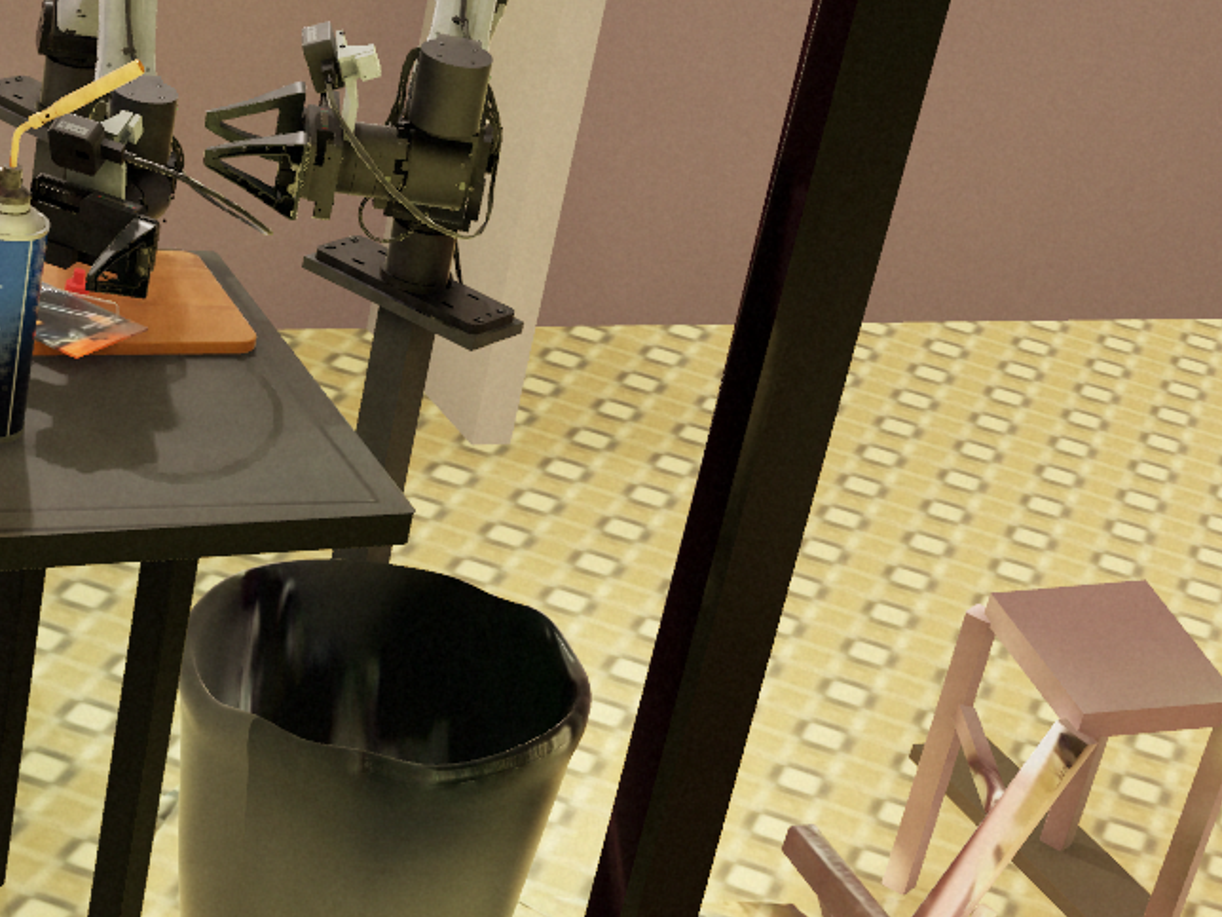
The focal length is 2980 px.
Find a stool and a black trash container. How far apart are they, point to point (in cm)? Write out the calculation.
Stool: pixel (1082, 665), depth ≈ 299.5 cm
Black trash container: pixel (391, 824), depth ≈ 260.9 cm
Gap in the image plane ≈ 69.7 cm
Depth gap = 299.5 - 260.9 = 38.6 cm
Straight-line distance = sqrt(gap in the image plane^2 + depth gap^2) = sqrt(69.7^2 + 38.6^2) = 79.7 cm
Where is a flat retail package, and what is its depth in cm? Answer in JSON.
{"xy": [57, 314], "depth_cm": 260.1}
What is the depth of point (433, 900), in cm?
267.9
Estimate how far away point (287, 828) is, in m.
2.631
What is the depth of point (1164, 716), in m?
2.959
